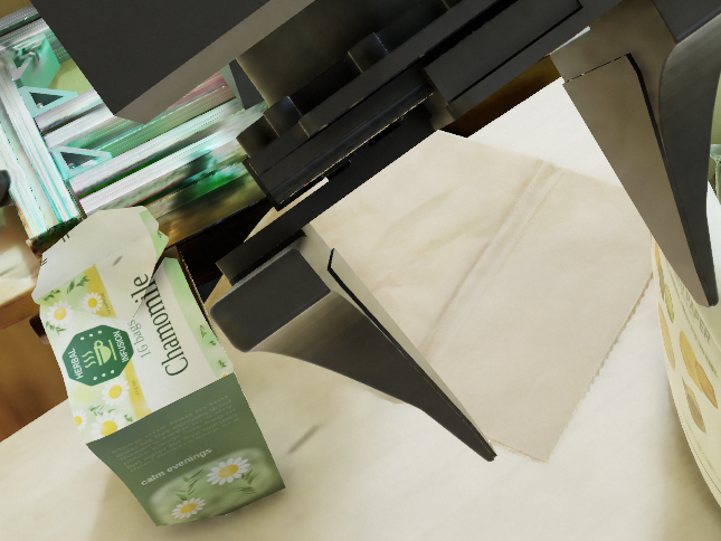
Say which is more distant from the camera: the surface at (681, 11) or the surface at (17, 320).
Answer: the surface at (17, 320)
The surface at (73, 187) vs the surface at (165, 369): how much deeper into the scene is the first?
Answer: 13.2 inches
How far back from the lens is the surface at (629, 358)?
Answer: 22.4 inches
